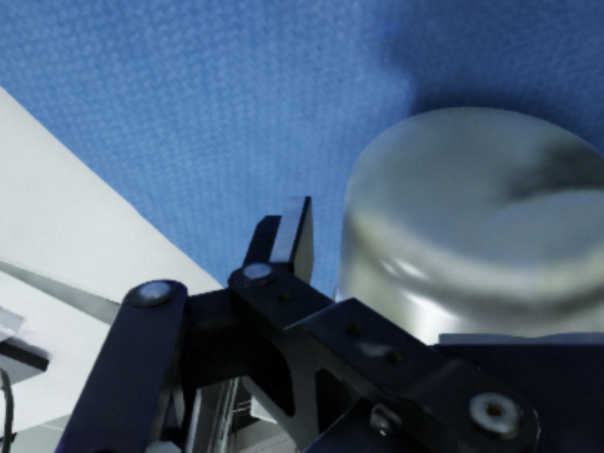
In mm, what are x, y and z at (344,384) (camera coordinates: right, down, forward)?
(8, 27, 98)

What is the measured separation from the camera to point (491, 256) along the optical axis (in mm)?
116

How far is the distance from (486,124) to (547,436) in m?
0.097

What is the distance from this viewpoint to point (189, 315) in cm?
11.1

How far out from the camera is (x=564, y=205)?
0.125 meters

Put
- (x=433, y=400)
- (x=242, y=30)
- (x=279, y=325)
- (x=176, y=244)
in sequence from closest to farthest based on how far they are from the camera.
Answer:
(x=433, y=400) → (x=279, y=325) → (x=242, y=30) → (x=176, y=244)

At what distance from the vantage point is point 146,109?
0.552 ft

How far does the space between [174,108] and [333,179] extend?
0.057 m

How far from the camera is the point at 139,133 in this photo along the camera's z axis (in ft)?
0.582

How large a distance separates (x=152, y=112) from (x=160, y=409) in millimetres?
105

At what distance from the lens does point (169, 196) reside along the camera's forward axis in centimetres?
20.6

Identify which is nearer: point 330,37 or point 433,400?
point 433,400

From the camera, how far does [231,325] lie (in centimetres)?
11.1

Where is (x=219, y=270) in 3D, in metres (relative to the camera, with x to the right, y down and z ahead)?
(-0.034, 0.018, 0.242)

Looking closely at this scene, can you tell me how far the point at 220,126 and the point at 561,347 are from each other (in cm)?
12.1

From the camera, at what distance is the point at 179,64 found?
15.3cm

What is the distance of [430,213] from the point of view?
0.415ft

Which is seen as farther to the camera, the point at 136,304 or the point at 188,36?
the point at 188,36

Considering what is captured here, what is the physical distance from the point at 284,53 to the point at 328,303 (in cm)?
7.5

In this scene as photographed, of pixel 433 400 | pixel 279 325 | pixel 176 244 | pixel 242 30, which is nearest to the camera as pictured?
pixel 433 400

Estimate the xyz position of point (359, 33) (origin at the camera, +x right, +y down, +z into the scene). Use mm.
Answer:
(15, -50, 141)

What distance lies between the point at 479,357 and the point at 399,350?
0.048 feet
